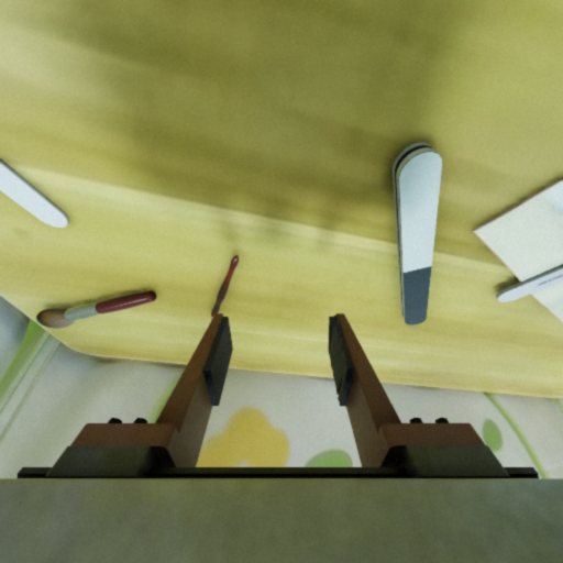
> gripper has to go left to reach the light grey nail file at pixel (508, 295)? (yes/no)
No.
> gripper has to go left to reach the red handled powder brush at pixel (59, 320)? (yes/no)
Yes.
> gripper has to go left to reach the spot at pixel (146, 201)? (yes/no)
Yes.
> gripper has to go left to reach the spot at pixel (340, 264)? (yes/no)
No.
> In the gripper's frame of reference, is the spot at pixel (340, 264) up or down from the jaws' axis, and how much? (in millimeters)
12 mm up.
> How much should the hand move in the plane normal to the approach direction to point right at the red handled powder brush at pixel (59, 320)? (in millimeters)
225 mm left, 58 mm down.
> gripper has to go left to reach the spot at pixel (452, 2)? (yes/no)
No.
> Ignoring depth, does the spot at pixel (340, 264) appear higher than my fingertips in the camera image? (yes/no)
Yes.
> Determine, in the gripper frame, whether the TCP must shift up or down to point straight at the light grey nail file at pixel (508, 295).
Down.
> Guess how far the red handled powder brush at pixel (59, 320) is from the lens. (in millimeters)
227 mm.
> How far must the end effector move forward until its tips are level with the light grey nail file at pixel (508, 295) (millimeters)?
64 mm.
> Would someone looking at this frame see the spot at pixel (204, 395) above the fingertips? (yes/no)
No.
